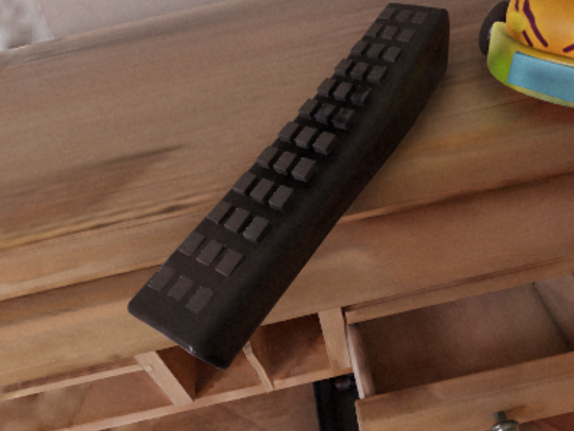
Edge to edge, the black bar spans 43 millimeters.
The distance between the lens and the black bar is 159 millimeters.
